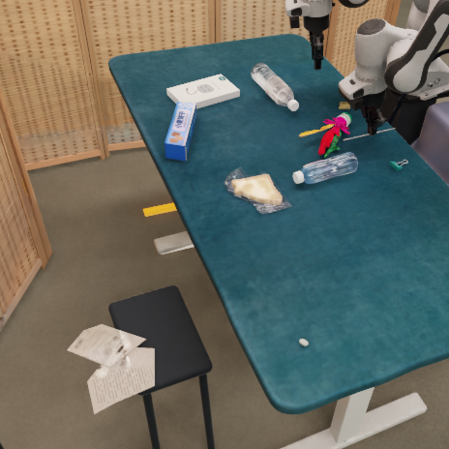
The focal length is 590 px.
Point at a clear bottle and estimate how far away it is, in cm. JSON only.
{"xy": [338, 168], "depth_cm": 156.2}
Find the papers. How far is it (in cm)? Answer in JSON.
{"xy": [112, 344], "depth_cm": 148.9}
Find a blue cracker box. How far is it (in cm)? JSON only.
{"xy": [186, 125], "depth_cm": 162.4}
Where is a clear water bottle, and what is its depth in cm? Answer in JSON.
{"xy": [271, 84], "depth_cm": 180.7}
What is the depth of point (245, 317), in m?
1.24
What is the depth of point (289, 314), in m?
1.26
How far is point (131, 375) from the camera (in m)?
1.43
